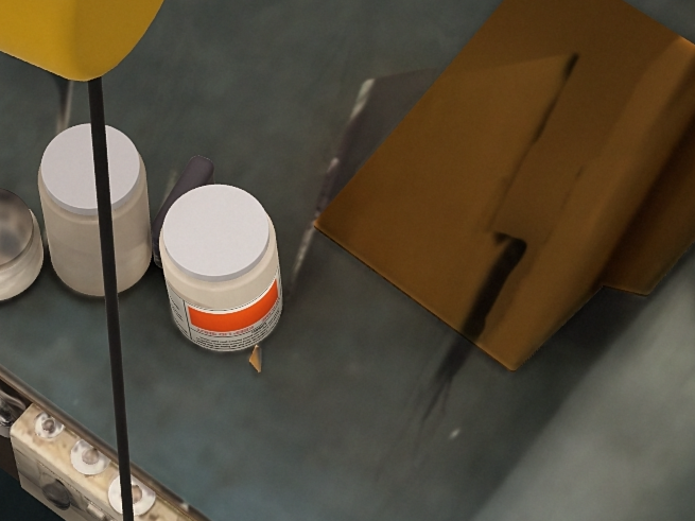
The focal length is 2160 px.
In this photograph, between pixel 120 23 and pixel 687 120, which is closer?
pixel 120 23

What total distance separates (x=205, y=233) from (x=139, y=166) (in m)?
0.07

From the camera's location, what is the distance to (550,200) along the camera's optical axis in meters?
1.82

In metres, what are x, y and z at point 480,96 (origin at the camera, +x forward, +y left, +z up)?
(1.866, -0.114, 0.141)

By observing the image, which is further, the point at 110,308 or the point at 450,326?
the point at 450,326

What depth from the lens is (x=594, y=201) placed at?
1823 millimetres

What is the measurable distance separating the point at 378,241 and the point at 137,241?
20.9cm

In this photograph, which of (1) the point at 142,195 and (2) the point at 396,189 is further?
(2) the point at 396,189

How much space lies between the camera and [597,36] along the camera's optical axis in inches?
74.78

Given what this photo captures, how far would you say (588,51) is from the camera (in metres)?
1.89

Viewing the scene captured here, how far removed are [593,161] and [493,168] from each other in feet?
0.28

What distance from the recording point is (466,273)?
178.6 cm

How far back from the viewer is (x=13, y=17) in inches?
24.76

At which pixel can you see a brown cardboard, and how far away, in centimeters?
[571,181], 183.1 centimeters

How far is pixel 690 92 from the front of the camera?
73.87 inches

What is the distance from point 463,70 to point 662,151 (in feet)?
0.61

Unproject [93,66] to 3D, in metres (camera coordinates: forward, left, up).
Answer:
(0.655, 0.077, 0.059)

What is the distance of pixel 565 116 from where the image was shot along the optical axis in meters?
1.86
